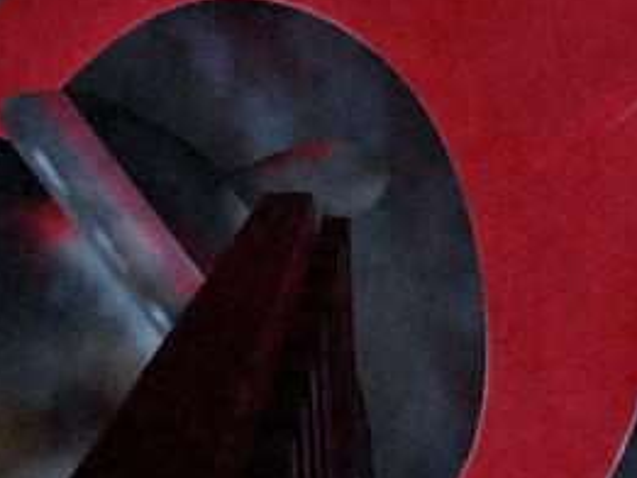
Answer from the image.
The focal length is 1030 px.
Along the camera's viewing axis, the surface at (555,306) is 8 centimeters out.
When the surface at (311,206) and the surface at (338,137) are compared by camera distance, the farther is the surface at (338,137).
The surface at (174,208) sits 11 centimeters from the camera.
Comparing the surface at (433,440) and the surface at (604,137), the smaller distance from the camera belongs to the surface at (604,137).
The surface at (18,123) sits 9 centimeters from the camera.
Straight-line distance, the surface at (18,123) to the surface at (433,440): 5 centimeters.
